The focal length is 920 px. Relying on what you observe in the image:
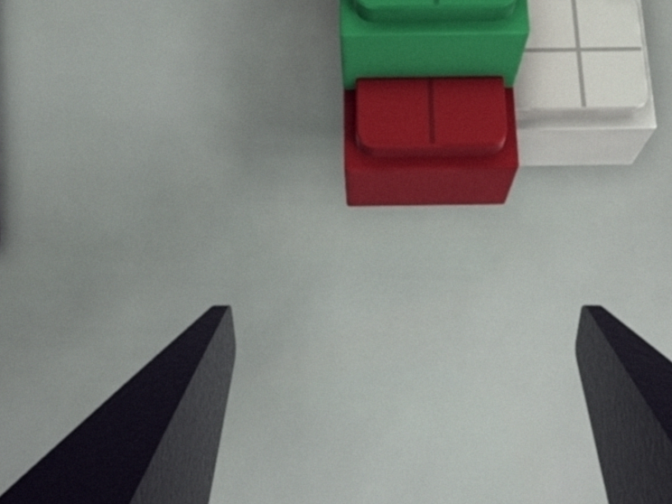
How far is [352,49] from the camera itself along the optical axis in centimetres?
15.3

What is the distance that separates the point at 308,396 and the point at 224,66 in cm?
10.5

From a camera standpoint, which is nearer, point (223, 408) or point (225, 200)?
point (223, 408)

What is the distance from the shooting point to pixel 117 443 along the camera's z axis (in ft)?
0.34

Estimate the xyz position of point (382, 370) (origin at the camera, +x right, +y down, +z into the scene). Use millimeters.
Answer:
(14, 35, 268)

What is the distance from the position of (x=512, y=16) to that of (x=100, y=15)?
0.11m

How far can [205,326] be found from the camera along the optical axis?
129 millimetres

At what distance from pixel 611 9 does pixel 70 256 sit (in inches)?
5.97

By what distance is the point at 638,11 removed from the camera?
0.19m

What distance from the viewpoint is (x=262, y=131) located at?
22.7 centimetres

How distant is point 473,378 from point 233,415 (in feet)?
0.24

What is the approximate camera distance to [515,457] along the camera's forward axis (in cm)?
28.7

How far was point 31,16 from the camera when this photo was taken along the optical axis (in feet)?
0.70

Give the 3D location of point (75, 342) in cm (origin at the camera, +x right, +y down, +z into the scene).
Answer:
(-7.4, 2.6, 26.5)

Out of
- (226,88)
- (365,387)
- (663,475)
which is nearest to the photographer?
(663,475)

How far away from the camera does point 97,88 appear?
0.22 meters

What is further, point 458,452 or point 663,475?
point 458,452
